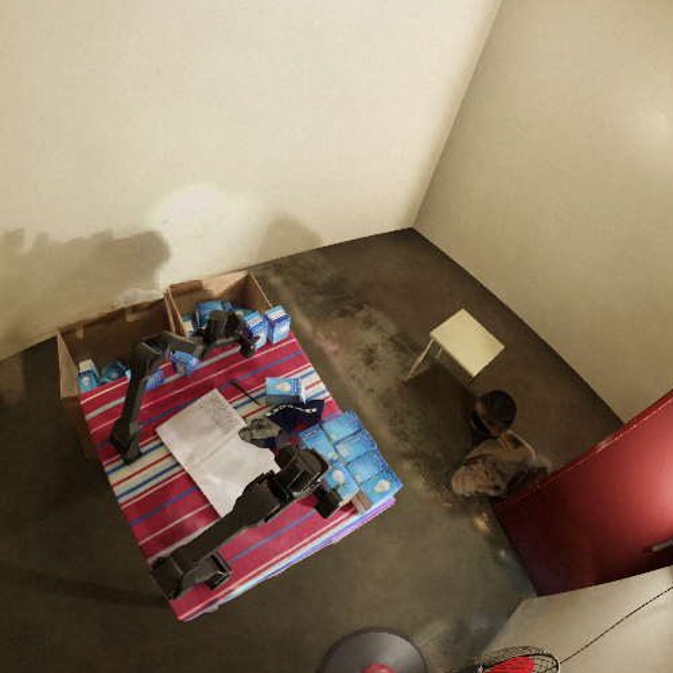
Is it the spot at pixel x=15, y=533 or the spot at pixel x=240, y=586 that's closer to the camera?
spot at pixel x=240, y=586
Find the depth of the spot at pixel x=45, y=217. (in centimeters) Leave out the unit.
170
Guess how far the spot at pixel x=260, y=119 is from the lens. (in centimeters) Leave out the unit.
202
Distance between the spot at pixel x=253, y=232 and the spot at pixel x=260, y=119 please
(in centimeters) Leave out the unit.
80
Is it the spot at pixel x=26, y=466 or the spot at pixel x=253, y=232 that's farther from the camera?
spot at pixel x=253, y=232
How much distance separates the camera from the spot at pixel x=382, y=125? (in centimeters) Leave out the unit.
247
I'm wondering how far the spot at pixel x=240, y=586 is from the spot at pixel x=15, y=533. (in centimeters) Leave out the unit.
147
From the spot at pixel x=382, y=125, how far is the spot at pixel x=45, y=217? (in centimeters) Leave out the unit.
201
